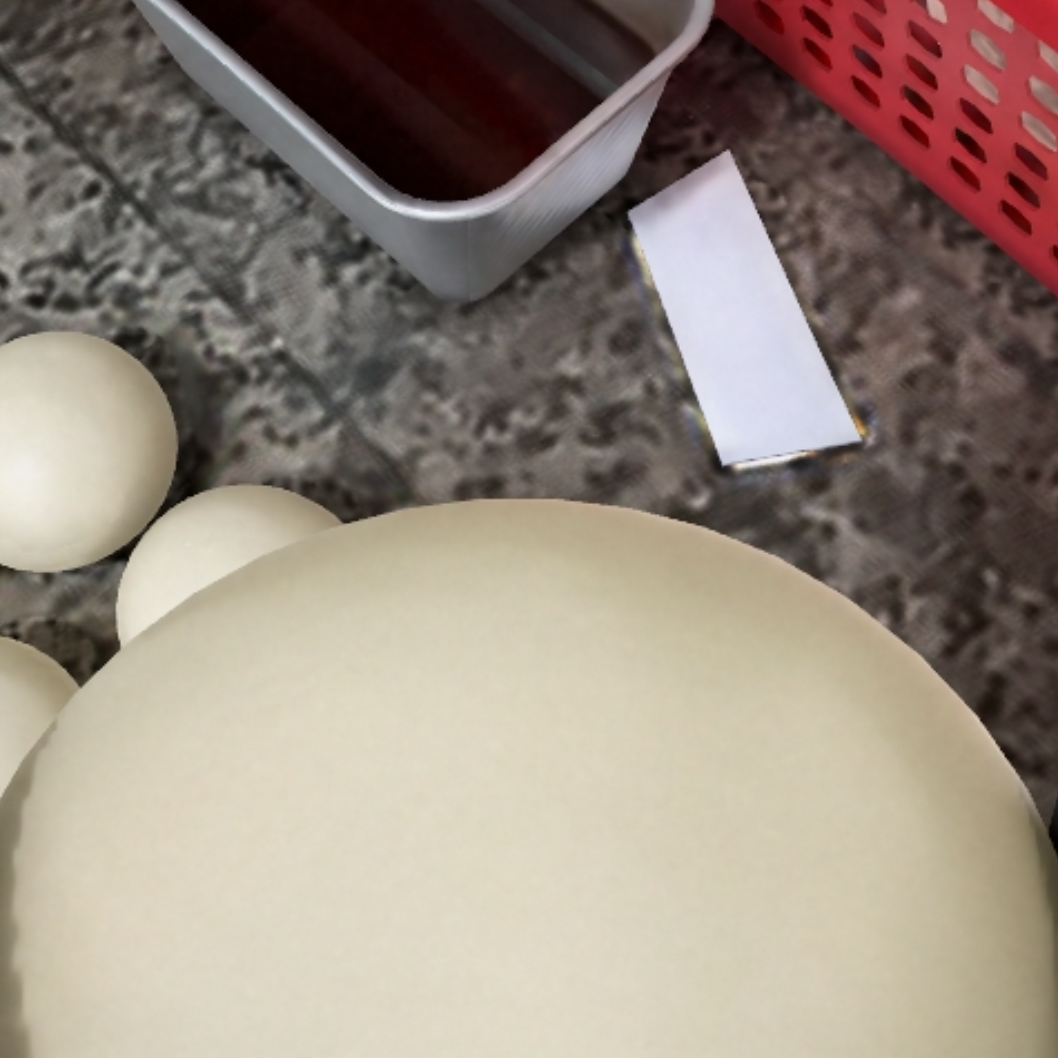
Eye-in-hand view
**Planning a pinch grasp on the white paper label: how wide is it? Say it as you would aloud.**
Three centimetres.

